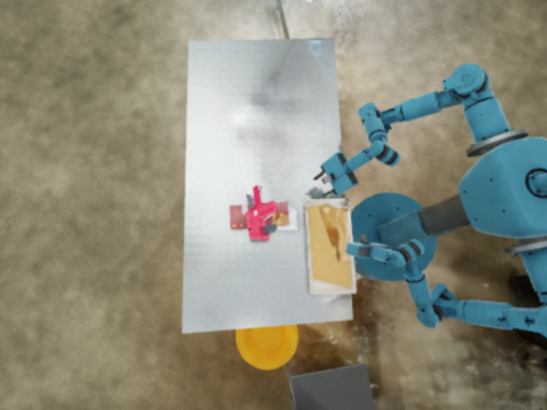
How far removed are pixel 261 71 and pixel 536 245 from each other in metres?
1.32

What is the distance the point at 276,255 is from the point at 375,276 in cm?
88.9

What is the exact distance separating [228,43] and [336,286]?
1284mm

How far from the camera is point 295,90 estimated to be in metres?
1.71

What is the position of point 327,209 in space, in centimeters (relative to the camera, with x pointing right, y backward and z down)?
(23.8, -154.9, 1.9)

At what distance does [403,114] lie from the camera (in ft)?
4.59

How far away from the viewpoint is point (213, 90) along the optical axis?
1693 millimetres

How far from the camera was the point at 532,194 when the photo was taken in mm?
1041

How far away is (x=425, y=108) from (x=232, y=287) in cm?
105.5

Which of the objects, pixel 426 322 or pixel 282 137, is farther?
pixel 282 137

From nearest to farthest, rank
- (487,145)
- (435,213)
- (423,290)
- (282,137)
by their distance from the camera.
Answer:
(487,145)
(423,290)
(435,213)
(282,137)

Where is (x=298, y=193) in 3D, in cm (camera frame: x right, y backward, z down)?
(11.4, -159.8, -5.4)

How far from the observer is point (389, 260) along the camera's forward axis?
1251 mm

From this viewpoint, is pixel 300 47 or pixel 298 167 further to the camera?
pixel 300 47

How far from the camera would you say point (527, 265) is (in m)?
1.10

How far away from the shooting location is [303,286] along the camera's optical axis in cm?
150.9

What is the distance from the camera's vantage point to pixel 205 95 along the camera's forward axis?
1687 mm
